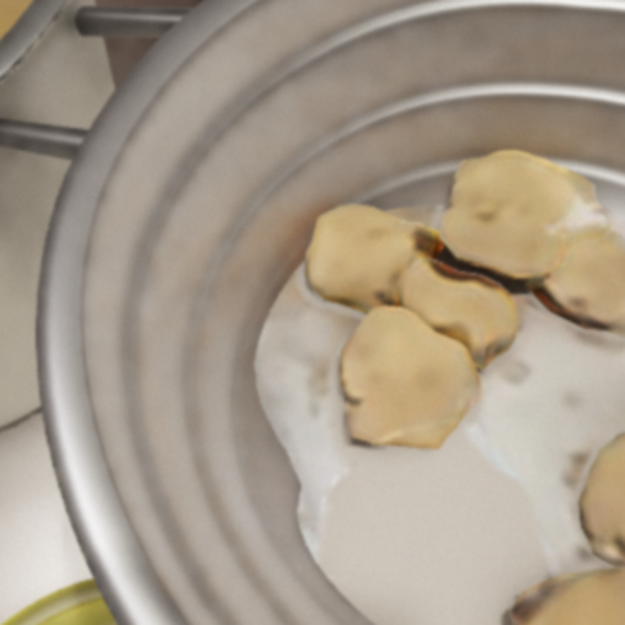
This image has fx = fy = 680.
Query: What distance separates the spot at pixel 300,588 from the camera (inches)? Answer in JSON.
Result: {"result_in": 9}
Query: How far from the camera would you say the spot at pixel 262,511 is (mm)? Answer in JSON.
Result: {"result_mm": 253}
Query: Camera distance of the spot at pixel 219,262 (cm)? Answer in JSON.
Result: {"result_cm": 28}
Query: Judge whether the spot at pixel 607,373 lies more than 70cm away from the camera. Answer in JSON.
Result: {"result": false}
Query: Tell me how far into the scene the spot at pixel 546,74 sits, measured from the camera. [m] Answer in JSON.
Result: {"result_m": 0.34}
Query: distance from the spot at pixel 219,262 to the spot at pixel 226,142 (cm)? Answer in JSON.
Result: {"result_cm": 5}
